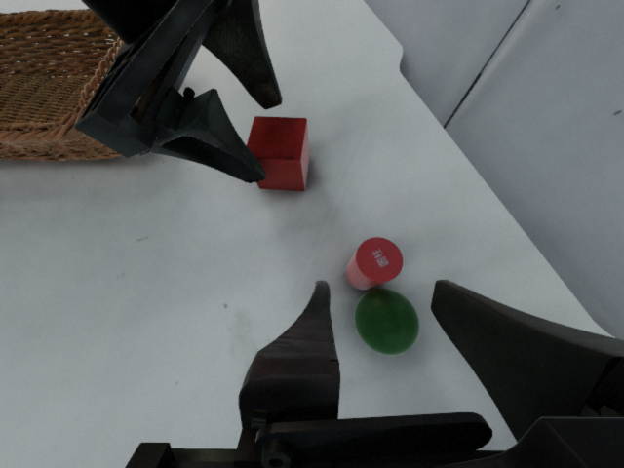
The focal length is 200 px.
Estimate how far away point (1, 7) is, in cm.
38.4
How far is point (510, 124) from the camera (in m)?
0.20
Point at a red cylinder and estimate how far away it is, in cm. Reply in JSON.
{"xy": [378, 256], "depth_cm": 12.5}
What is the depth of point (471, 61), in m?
0.22
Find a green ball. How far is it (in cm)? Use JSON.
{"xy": [386, 321], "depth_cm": 12.7}
